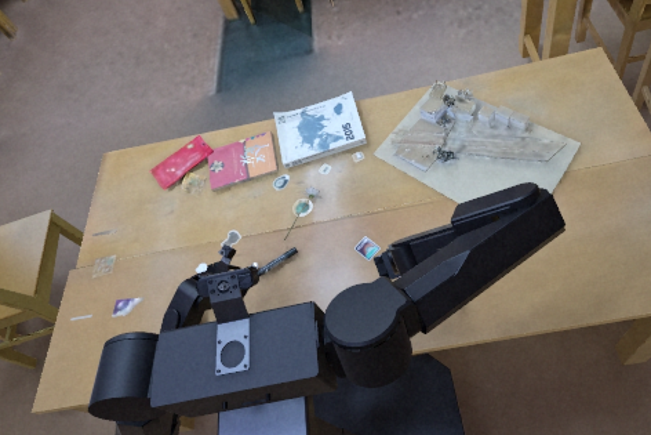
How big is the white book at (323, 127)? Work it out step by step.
Actual size ≈ 27.8 cm
Endpoints: (278, 140), (359, 118)
Apparent size = √((359 − 278)² + (140 − 118)²) = 84 px
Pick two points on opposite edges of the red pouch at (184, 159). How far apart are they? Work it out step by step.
Actual size ≈ 20.4 cm
Endpoints: (157, 180), (206, 143)
Apparent size = √((206 − 157)² + (180 − 143)²) = 61 px
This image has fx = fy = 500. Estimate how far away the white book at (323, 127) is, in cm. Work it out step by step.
Distance from the camera = focal length × actual size / apparent size = 500 × 27.8 / 84 = 165.5 cm
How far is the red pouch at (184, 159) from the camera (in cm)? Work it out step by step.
Distance from the camera = focal length × actual size / apparent size = 500 × 20.4 / 61 = 167.2 cm
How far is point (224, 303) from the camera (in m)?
0.785
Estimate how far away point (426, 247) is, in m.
0.990
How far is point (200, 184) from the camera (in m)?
1.670
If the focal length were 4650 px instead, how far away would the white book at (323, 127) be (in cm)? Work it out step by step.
Distance from the camera = focal length × actual size / apparent size = 4650 × 27.8 / 84 = 1538.9 cm
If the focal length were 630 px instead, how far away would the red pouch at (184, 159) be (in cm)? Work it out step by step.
Distance from the camera = focal length × actual size / apparent size = 630 × 20.4 / 61 = 210.7 cm
